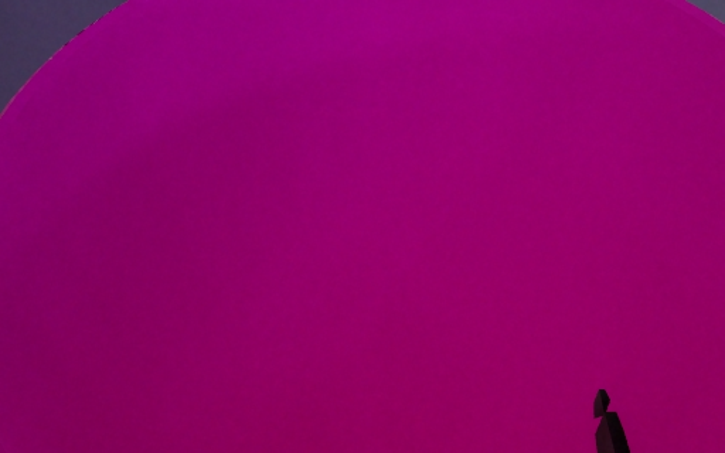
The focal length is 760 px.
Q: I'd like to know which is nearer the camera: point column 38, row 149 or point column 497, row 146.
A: point column 38, row 149
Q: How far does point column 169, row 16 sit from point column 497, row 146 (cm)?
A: 5.2 centimeters
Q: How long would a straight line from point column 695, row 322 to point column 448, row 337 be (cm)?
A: 5.4 centimeters
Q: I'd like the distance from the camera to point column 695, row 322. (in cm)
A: 9.7 centimeters
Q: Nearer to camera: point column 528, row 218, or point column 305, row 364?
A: point column 528, row 218
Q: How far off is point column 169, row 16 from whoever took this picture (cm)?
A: 8.8 centimeters
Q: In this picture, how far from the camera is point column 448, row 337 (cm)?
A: 14.4 centimeters
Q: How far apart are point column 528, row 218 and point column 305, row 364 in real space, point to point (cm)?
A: 5.1 centimeters
